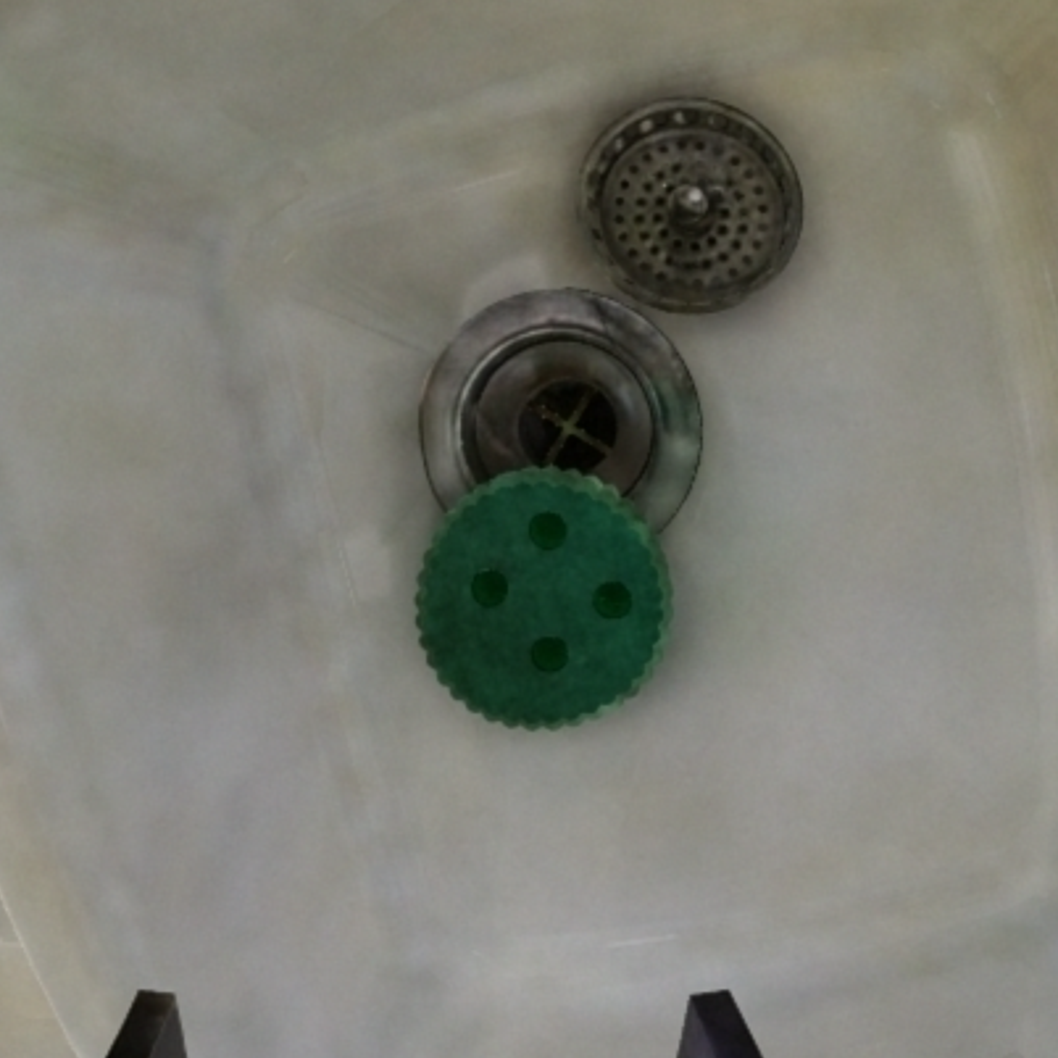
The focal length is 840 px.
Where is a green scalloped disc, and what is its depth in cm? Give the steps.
Position in the image: (554, 646)
Edges: (413, 598), (670, 598)
Span in the image = 670 − 413 = 257 px
True span ≈ 9.6 cm
Distance from the camera = focal length × true span ÷ span in the image = 840 × 9.6 ÷ 257 = 31.4 cm
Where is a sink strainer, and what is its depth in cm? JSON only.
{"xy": [685, 206], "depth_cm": 27.5}
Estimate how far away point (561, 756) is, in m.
0.354
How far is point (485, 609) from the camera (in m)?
0.312
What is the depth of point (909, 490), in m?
0.298
